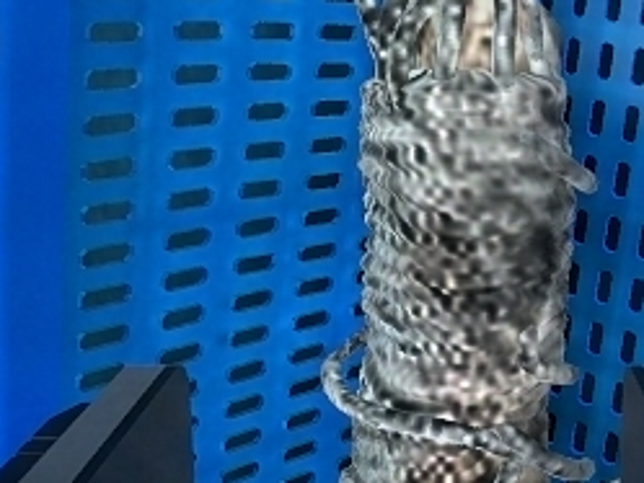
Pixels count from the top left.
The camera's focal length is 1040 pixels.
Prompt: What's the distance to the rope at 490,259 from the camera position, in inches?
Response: 7.6 in

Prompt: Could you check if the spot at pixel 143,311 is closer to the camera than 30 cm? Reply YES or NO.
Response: YES

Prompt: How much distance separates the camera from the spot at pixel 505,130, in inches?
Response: 7.4 in

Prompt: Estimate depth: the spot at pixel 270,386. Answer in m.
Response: 0.224 m

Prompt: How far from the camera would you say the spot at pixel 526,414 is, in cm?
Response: 20.8 cm

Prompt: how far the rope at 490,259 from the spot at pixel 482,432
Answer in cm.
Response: 3.5 cm

